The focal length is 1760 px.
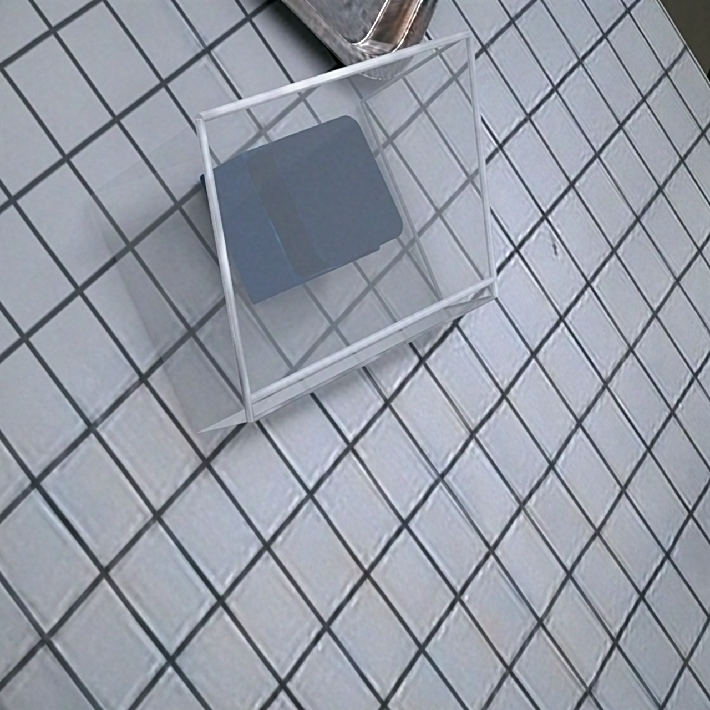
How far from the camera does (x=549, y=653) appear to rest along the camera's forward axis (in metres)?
0.903

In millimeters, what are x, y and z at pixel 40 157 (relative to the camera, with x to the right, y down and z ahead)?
(-136, -85, 762)

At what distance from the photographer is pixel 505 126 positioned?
1000 millimetres

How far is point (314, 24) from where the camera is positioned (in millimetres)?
883

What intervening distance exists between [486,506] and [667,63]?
0.381m

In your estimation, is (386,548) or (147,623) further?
(386,548)

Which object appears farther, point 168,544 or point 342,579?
point 342,579

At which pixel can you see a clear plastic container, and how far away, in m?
[227,250], 0.728 m

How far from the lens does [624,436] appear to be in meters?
0.998

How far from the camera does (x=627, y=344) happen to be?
1024 millimetres

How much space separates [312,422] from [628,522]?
0.235 metres

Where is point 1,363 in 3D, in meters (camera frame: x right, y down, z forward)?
(-0.144, 0.003, 0.719)

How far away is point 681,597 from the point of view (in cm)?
99.4

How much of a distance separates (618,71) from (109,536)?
51.6 cm

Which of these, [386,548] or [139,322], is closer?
[139,322]

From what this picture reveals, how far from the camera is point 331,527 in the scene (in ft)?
2.696

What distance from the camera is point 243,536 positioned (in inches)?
30.83

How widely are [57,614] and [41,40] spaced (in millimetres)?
256
